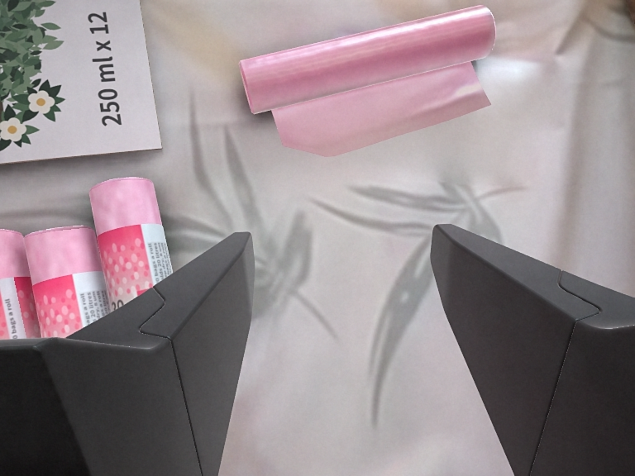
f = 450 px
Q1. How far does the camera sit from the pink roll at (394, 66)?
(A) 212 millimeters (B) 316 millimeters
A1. A

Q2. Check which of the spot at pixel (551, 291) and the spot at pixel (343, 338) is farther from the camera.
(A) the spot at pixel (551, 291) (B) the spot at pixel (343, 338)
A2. B

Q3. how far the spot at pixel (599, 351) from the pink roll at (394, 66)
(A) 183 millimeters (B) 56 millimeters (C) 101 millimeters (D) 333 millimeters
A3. A

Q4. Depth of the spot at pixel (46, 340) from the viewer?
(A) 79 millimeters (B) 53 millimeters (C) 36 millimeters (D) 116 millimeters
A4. C

